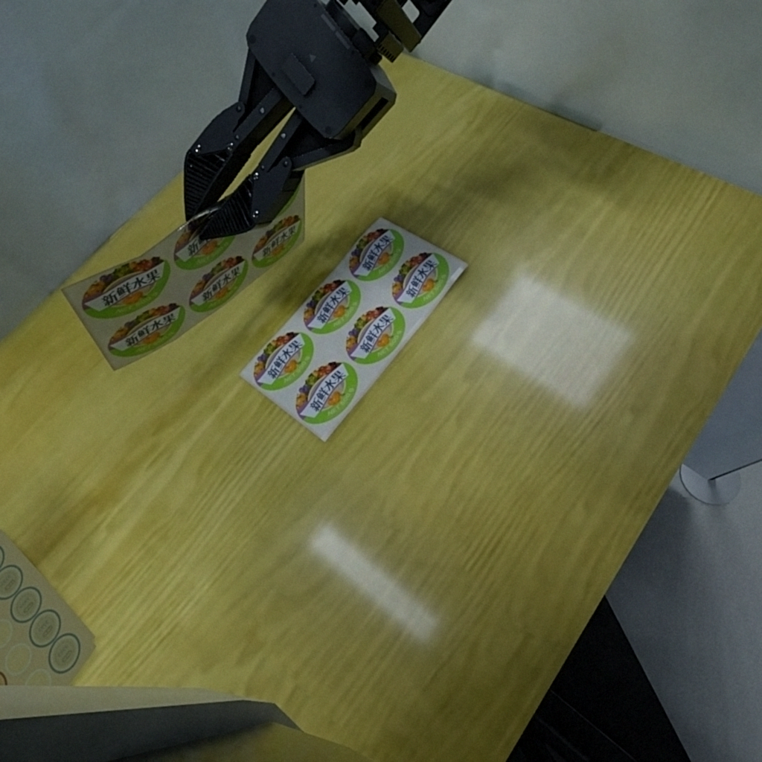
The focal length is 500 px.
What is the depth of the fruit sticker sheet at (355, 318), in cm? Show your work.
Actual size ~ 22.0 cm
Edge pixels: (281, 408), (422, 238)
Size in pixels = sqrt((422 - 281)**2 + (408 - 238)**2) = 221 px
Depth = focal length * actual size / size in pixels = 500 * 22.0 / 221 = 49.8 cm
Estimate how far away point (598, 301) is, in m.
0.46
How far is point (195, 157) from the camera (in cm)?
35.0
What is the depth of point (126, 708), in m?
0.03
